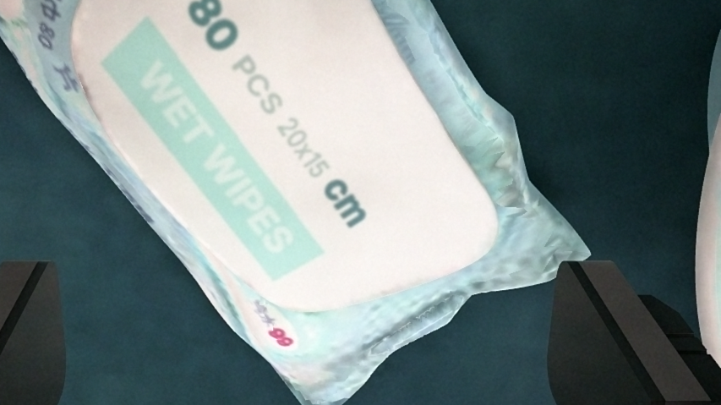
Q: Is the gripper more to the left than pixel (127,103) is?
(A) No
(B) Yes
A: A
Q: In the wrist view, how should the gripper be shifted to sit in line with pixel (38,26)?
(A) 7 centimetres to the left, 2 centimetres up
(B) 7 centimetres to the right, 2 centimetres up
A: A
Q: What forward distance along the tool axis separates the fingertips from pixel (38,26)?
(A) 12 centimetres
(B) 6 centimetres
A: A
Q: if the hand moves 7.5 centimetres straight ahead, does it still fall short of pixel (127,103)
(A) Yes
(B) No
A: A
